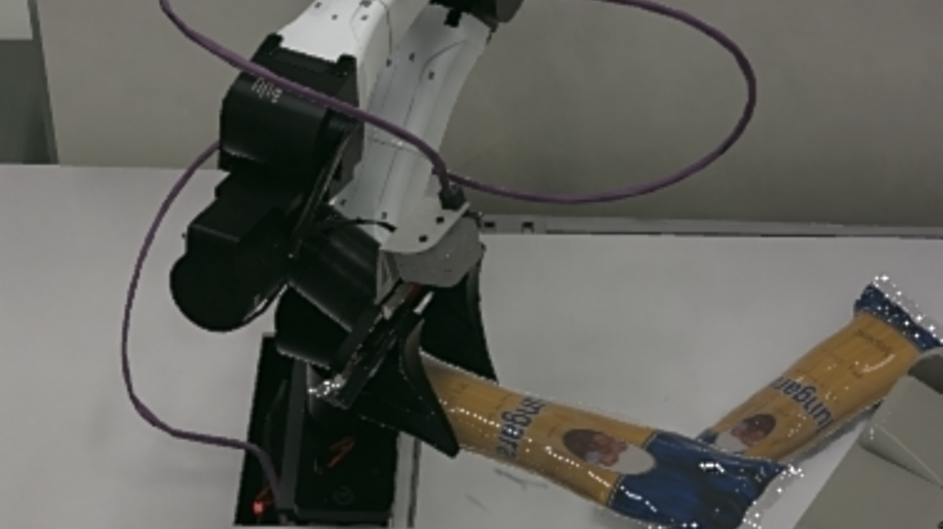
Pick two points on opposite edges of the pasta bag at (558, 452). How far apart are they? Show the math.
Real span ≈ 21.0 cm
Edge pixels: (446, 418), (763, 515)
Apparent span = √((763 − 446)² + (515 − 418)²) = 332 px
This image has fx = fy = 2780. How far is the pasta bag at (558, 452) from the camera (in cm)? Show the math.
Depth = focal length × real span ÷ apparent span = 2780 × 21.0 ÷ 332 = 175.8 cm
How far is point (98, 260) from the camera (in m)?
2.208
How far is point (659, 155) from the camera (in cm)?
220.1
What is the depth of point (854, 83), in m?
2.125
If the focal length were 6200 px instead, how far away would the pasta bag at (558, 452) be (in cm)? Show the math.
Depth = focal length × real span ÷ apparent span = 6200 × 21.0 ÷ 332 = 392.2 cm
